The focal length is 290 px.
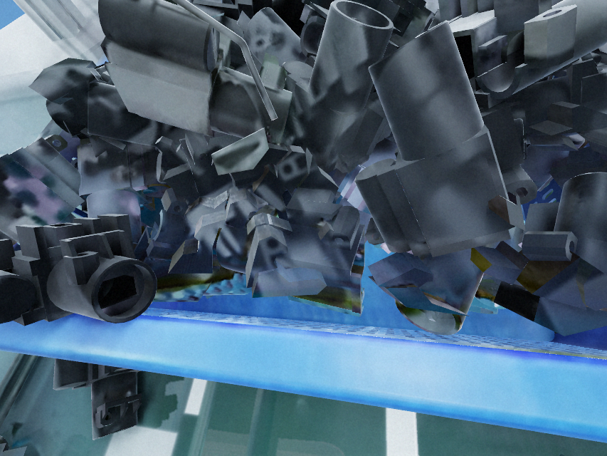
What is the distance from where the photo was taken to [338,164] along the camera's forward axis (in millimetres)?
153

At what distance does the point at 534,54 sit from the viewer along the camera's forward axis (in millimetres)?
78

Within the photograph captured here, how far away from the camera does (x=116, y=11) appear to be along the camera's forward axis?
0.332 feet

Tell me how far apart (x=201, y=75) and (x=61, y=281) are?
3.93 inches

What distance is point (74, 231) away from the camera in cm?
13.6

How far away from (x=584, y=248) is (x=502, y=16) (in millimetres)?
79

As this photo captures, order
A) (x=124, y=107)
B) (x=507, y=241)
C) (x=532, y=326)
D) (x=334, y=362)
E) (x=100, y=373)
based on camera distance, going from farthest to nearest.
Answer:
(x=100, y=373), (x=532, y=326), (x=124, y=107), (x=507, y=241), (x=334, y=362)

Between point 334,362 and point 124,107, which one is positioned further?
point 124,107

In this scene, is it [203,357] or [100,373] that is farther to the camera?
[100,373]

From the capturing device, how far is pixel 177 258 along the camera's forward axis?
13.6cm

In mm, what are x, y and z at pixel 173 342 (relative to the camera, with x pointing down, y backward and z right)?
(45, -117, -51)

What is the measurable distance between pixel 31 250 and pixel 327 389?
13.4cm

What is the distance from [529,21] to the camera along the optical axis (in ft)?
0.250

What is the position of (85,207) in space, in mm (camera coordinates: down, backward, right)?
(-13, -199, -143)

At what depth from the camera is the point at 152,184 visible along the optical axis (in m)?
0.191

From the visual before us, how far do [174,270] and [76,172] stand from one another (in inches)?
4.29

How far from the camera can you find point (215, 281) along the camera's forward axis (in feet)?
0.563
